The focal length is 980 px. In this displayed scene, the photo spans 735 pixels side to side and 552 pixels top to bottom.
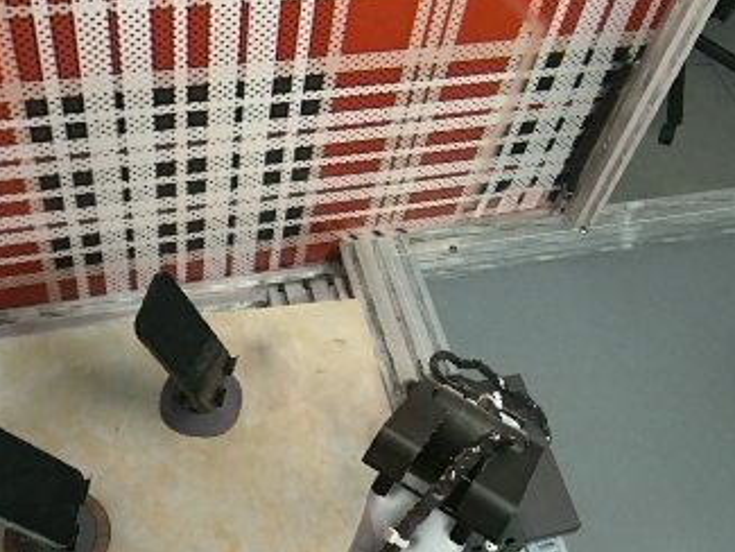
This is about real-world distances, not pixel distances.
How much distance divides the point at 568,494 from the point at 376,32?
0.50 metres

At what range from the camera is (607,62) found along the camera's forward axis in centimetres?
103.7

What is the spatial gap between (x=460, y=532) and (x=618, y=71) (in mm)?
661

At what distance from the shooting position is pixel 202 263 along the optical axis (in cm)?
114.0

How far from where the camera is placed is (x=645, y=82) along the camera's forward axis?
1.04 meters

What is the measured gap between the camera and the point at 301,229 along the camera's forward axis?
44.78 inches

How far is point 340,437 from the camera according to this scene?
3.355ft

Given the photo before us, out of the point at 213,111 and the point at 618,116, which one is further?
the point at 618,116

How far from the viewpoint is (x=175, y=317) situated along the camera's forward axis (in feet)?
2.96

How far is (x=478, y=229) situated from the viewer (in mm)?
1237

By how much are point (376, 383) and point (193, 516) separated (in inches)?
9.52

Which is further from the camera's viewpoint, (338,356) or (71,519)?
(338,356)

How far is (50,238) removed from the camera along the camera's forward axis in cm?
102.6

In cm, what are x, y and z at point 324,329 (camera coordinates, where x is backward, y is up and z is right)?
(-109.6, -5.9, -4.7)

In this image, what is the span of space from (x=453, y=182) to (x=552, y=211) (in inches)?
7.13

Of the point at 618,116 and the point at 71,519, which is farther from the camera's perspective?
the point at 618,116

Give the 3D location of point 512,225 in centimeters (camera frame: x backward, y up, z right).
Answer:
(-125.0, 6.5, 18.6)
